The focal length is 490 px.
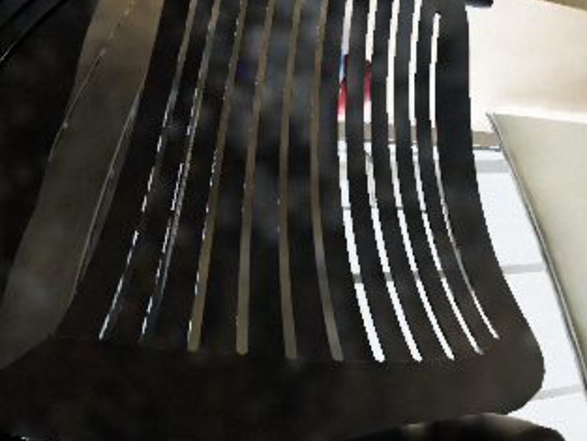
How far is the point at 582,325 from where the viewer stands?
3.085ft

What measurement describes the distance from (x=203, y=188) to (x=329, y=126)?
12.5 centimetres

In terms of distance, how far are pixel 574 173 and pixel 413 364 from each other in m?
1.250

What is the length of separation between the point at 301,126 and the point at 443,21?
0.214 meters

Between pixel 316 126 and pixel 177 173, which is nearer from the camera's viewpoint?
pixel 177 173

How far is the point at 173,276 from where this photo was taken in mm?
292

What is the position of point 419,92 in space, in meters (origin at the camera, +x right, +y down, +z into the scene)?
(0.123, -0.126, 0.464)

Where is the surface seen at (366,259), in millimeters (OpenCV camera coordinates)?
(51, 28, 342)

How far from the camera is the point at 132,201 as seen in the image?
34.7 cm

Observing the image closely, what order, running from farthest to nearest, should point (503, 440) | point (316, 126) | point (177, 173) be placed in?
point (316, 126)
point (177, 173)
point (503, 440)

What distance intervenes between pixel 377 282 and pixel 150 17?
1.739 feet

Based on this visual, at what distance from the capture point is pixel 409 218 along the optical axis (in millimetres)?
393

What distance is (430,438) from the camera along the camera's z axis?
8.7 cm

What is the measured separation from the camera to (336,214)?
0.364 meters

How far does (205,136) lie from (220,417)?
0.239 m

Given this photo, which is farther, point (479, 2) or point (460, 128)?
point (479, 2)

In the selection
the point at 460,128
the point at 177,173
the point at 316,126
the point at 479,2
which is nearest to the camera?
the point at 177,173

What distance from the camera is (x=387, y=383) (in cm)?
24.3

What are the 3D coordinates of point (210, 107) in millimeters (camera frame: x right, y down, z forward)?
(-69, -91, 395)

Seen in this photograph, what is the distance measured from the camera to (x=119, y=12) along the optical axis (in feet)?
2.154

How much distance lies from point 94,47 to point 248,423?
55.9cm

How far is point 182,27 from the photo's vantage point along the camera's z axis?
0.417m
